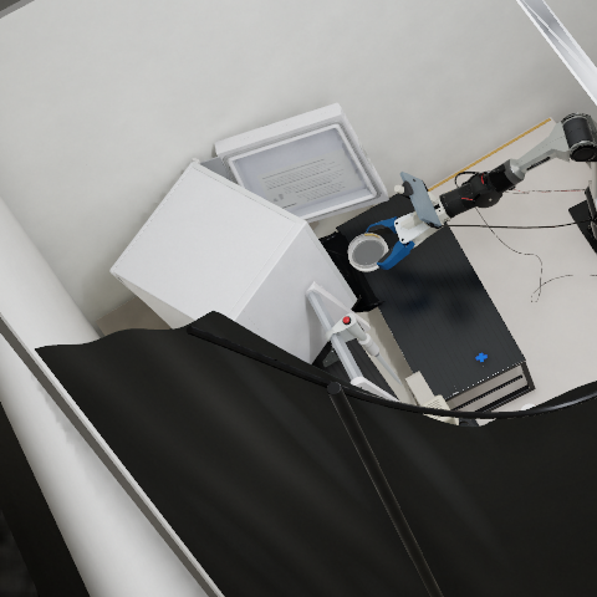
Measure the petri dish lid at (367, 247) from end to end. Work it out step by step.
Real span: about 9.2 cm
Edges: (354, 266), (377, 235)
Span in pixels = sqrt((377 - 354)^2 + (266 - 235)^2) = 39 px
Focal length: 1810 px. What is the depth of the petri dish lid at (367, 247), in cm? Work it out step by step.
Distance = focal length * real span / span in pixels = 1810 * 9.2 / 39 = 427.0 cm
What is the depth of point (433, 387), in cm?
405.4
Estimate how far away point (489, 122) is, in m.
4.448
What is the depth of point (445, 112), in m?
4.331
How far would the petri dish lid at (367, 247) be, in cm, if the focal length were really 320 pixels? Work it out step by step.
Distance = focal length * real span / span in pixels = 320 * 9.2 / 39 = 75.5 cm
